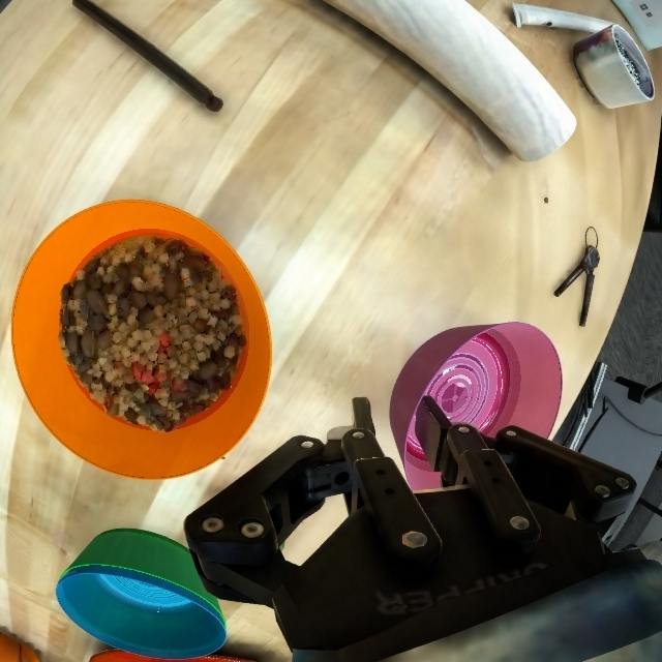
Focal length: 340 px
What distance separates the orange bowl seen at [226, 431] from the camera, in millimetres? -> It's 145 mm away.
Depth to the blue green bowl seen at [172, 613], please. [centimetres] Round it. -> 18 cm.
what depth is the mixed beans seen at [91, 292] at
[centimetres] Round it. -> 13 cm or so.
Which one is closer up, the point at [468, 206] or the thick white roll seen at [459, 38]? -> Looks like the thick white roll seen at [459, 38].
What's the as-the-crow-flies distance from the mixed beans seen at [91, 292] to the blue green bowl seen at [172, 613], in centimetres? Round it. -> approx 25 cm
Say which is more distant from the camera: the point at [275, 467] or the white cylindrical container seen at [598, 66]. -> That would be the white cylindrical container seen at [598, 66].
